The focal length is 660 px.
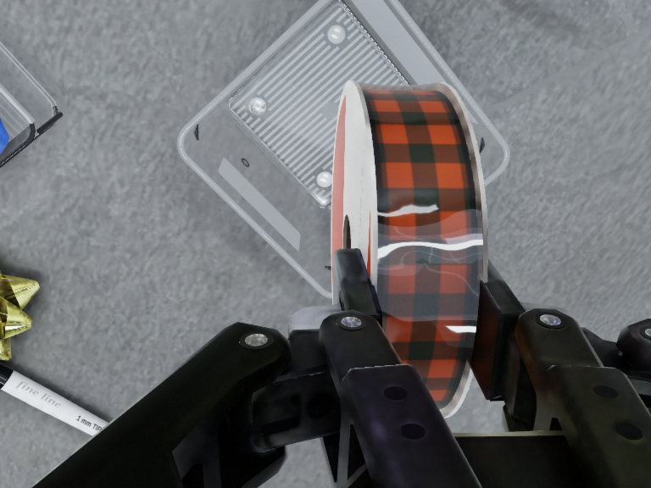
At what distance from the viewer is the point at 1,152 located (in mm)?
310

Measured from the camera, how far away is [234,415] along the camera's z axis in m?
0.12

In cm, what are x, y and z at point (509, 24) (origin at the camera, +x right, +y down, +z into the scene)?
(9.1, -10.9, 32.6)

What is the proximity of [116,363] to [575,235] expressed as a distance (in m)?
0.28

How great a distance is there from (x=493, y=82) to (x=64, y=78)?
21.2 centimetres

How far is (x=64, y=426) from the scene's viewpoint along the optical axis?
0.40 meters

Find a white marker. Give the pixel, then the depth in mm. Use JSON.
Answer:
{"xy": [67, 410], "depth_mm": 382}

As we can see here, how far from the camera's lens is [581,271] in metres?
0.39

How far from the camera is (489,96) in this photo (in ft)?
1.11

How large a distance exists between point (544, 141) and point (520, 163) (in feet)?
0.06

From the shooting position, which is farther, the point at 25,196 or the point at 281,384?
the point at 25,196

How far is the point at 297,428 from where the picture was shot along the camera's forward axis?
123 millimetres

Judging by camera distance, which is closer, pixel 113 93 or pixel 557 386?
pixel 557 386

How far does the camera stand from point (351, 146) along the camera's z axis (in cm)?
18.3

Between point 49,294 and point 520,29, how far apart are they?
0.934ft

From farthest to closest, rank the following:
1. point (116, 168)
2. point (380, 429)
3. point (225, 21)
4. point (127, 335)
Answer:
1. point (127, 335)
2. point (116, 168)
3. point (225, 21)
4. point (380, 429)

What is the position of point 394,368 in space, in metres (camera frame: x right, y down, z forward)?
(0.011, 0.020, 0.103)

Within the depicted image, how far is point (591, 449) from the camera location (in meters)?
0.09
